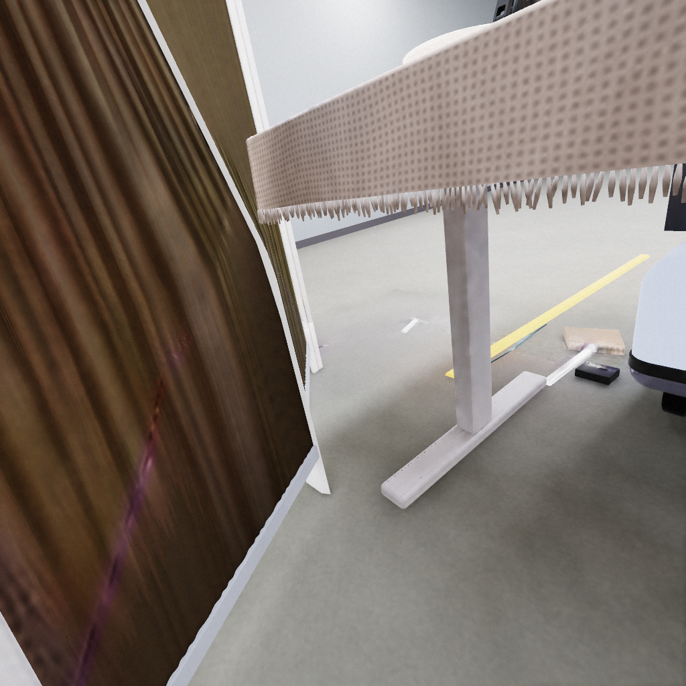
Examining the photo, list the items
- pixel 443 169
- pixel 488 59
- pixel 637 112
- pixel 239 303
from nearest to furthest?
pixel 637 112 < pixel 488 59 < pixel 443 169 < pixel 239 303

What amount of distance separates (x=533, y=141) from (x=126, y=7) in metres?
0.534

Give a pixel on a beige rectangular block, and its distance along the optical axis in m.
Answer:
[601,344], 1.190 m

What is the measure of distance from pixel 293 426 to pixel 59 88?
577mm

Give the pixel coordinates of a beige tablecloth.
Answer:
[597, 87]

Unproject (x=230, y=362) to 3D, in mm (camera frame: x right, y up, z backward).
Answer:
(-167, -28, -564)

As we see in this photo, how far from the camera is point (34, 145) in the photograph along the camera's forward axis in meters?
0.326

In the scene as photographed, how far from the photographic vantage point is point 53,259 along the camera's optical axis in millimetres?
337

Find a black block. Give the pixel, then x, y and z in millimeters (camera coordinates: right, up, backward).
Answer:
[588,368], at (699, -73, -1089)

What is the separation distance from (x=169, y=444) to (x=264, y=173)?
1.388ft

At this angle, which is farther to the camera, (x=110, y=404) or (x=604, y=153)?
(x=110, y=404)

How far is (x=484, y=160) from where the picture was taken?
12.41 inches

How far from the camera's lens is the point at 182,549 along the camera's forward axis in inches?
19.34

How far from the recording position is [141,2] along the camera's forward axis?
1.687 feet

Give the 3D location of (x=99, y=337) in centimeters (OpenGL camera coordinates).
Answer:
(-23.9, 0.6, -37.5)

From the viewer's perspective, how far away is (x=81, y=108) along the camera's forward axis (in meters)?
0.375

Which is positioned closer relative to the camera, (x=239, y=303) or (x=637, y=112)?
(x=637, y=112)

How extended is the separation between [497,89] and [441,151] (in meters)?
0.065

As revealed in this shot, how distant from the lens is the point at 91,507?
373 millimetres

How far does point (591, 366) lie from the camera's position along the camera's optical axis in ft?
3.603
